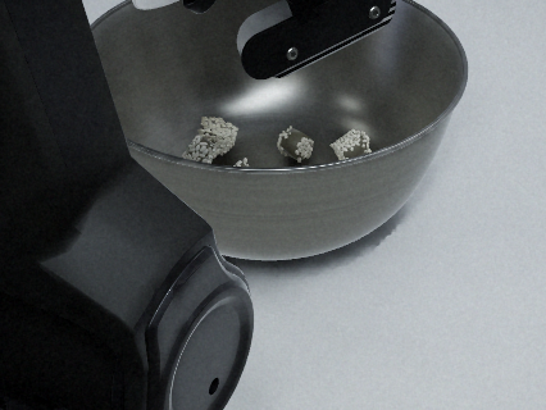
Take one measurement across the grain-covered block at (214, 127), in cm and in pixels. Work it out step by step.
Actual size ≈ 2.5 cm
Opposite edges: (203, 116), (232, 145)
Size in pixels = √((232 − 203)² + (145 − 116)²) = 41 px
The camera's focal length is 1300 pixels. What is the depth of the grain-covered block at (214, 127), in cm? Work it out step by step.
Distance from the camera = focal length × actual size ÷ size in pixels = 1300 × 2.5 ÷ 41 = 79.3 cm
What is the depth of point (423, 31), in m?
0.759
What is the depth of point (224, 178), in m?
0.630
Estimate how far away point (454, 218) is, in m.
0.754
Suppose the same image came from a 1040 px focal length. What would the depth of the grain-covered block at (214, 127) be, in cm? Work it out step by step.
Distance from the camera = focal length × actual size ÷ size in pixels = 1040 × 2.5 ÷ 41 = 63.4 cm
